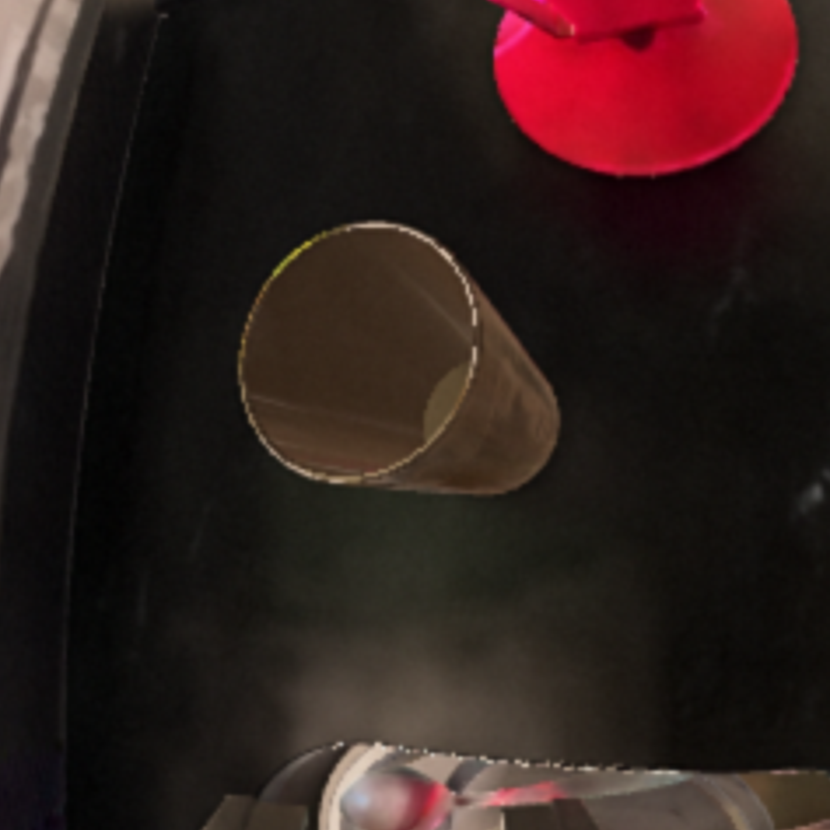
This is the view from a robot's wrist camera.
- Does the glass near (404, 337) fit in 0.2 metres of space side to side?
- Yes.
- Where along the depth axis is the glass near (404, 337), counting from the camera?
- Approximately 0.254 metres.
